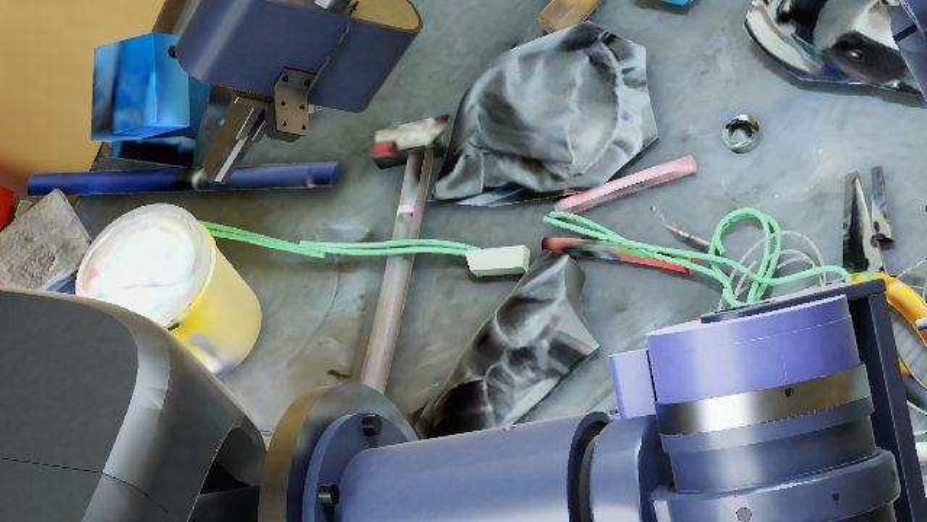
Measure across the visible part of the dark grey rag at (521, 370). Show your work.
Physical span: about 7.4 cm
Edges: (475, 332), (550, 394)
Apparent span = sqrt((550 - 475)^2 + (394 - 332)^2) = 97 px
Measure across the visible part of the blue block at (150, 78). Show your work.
Physical span: about 11.0 cm
Edges: (140, 162), (157, 32)
Apparent span = sqrt((157 - 140)^2 + (162 - 32)^2) = 131 px
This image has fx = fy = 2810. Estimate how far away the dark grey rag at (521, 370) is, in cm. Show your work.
Depth = focal length * physical span / apparent span = 2810 * 7.4 / 97 = 214.4 cm
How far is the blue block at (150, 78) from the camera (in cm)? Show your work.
Depth = focal length * physical span / apparent span = 2810 * 11.0 / 131 = 236.0 cm
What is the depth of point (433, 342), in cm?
209.3
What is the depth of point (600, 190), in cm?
208.4
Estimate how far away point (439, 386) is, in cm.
207.0
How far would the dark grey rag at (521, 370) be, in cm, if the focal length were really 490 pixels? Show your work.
Depth = focal length * physical span / apparent span = 490 * 7.4 / 97 = 37.4 cm
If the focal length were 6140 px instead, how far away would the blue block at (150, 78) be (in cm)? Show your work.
Depth = focal length * physical span / apparent span = 6140 * 11.0 / 131 = 515.6 cm
